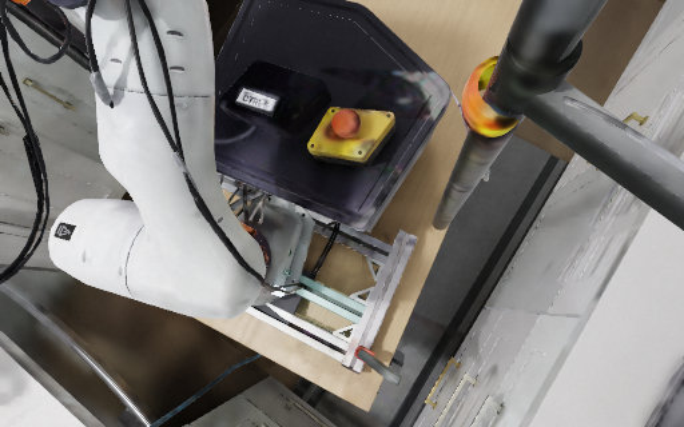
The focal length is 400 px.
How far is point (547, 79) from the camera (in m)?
0.198
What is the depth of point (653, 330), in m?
0.550
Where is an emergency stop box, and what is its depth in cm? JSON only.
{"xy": [354, 131], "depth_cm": 55.8}
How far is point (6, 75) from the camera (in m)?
1.025
